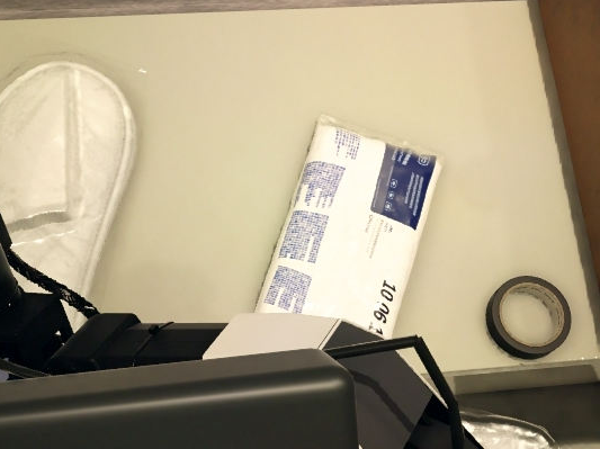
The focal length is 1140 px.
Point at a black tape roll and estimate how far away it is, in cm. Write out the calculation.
Position in the image: (531, 287)
Edges: (498, 288), (558, 347)
Size in pixels = √((558 - 498)² + (347 - 288)²) = 84 px
Physical size ≈ 6.2 cm
Depth = focal length × physical size / size in pixels = 1140 × 6.2 / 84 = 84.1 cm
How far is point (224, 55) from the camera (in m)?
0.94
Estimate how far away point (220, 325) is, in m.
0.62
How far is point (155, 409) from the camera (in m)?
0.31
